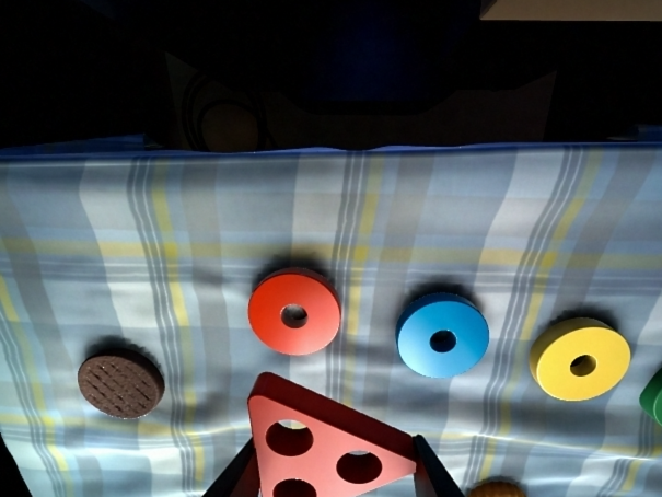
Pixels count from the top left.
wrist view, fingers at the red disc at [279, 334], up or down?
The gripper, to aim squarely at the red disc at [279, 334], must move in the image up.
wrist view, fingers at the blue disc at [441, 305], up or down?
The gripper, to aim squarely at the blue disc at [441, 305], must move in the image up.
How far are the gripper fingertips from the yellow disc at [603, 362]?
The straight-line distance between the gripper tips and the yellow disc at [603, 362] is 140 millimetres.
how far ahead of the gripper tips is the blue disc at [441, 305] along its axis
The gripper's remaining advance to be level with the blue disc at [441, 305] is 46 millimetres.
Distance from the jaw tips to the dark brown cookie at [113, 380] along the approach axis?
The approach-axis offset between the TCP and the dark brown cookie at [113, 380] is 67 millimetres.
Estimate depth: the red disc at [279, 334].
The distance from the camera to the red disc at [279, 334] is 136 millimetres.
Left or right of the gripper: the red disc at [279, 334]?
Horizontally, the red disc at [279, 334] is offset from the gripper to the left.
